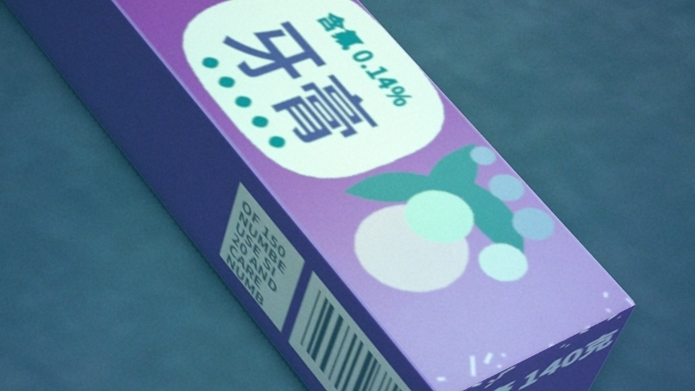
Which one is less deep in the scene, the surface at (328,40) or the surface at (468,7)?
The surface at (328,40).

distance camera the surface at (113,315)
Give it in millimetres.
397 mm.

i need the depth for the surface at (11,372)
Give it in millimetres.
382 mm.

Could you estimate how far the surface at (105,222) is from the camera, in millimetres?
414 mm.

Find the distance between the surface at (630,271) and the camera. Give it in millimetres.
441 mm.

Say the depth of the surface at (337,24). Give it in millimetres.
420 mm.

